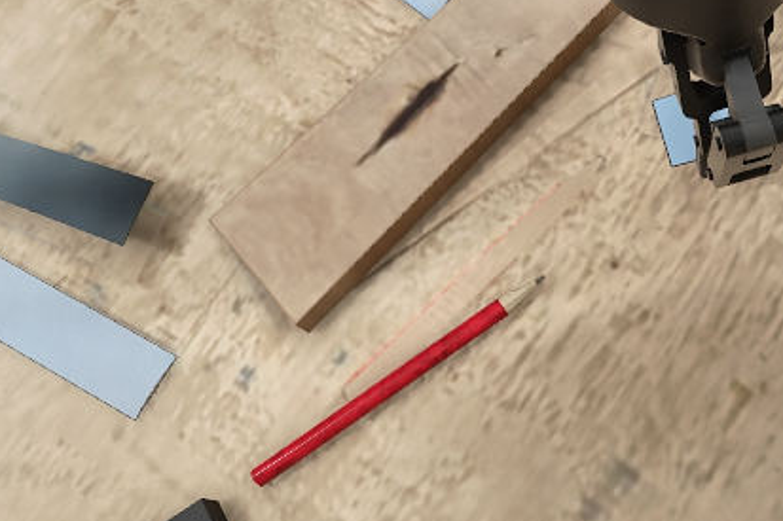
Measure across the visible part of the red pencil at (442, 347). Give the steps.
Physical size ~ 16.0 cm
Endpoints: (254, 480), (545, 276)
Size in pixels = sqrt((545 - 254)**2 + (480 - 276)**2) = 355 px
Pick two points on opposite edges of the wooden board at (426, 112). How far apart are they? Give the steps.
Physical size ~ 7.1 cm
Endpoints: (381, 62), (473, 163)
Size in pixels = sqrt((473 - 381)**2 + (163 - 62)**2) = 137 px
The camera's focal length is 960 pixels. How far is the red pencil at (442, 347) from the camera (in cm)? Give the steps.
Depth = focal length * physical size / size in pixels = 960 * 16.0 / 355 = 43.3 cm
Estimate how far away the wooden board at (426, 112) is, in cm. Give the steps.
Depth = focal length * physical size / size in pixels = 960 * 7.1 / 137 = 49.8 cm
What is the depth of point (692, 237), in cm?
42.9
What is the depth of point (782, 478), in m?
0.388
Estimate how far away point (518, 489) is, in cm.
41.1
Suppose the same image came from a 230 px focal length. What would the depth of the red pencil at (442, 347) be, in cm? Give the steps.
Depth = focal length * physical size / size in pixels = 230 * 16.0 / 355 = 10.4 cm
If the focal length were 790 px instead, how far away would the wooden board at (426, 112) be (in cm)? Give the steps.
Depth = focal length * physical size / size in pixels = 790 * 7.1 / 137 = 40.9 cm
